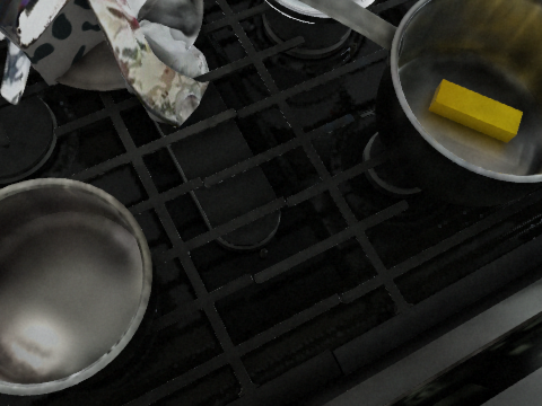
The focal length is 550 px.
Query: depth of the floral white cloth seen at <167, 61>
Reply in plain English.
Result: Estimated at 53.1 cm.
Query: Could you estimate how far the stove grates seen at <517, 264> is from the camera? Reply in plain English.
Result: Roughly 51.5 cm.
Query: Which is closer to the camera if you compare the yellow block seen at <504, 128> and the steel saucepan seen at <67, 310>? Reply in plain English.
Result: the steel saucepan
